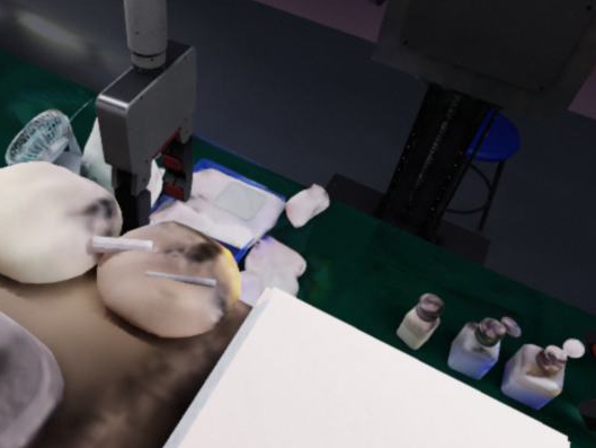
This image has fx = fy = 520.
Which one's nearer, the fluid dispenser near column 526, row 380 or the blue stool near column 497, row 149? fluid dispenser
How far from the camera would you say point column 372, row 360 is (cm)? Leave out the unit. 36.6
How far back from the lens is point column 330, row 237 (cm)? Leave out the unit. 107.1
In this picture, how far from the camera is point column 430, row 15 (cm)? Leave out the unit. 81.5
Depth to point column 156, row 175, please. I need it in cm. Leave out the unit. 100.8
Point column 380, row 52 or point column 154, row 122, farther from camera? point column 380, row 52
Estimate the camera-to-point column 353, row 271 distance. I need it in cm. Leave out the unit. 102.5
